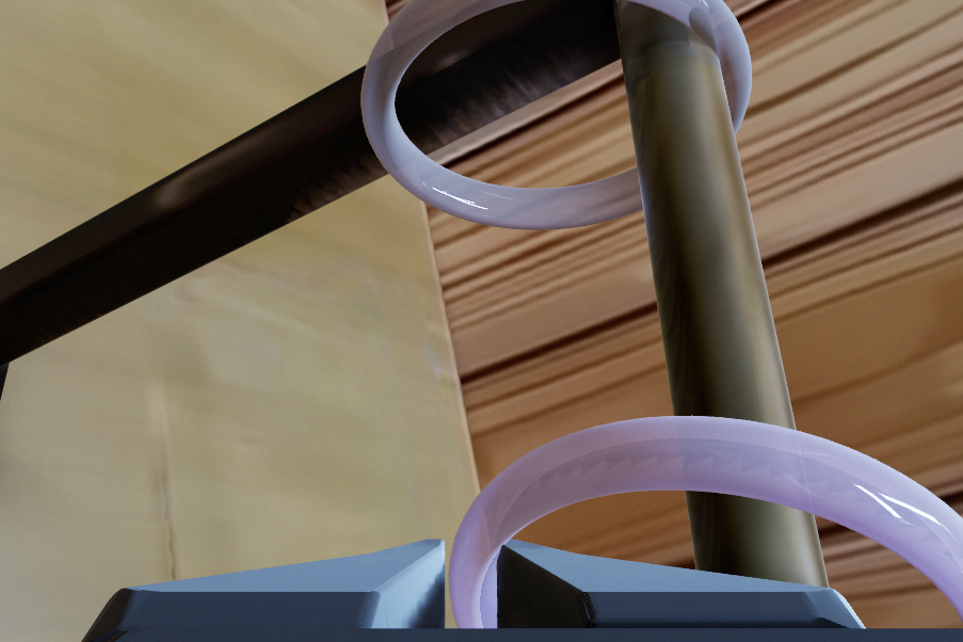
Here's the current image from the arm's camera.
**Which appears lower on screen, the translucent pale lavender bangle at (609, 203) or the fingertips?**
the fingertips

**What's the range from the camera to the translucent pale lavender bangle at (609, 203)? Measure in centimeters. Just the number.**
22.1

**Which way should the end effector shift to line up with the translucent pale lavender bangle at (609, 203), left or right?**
right

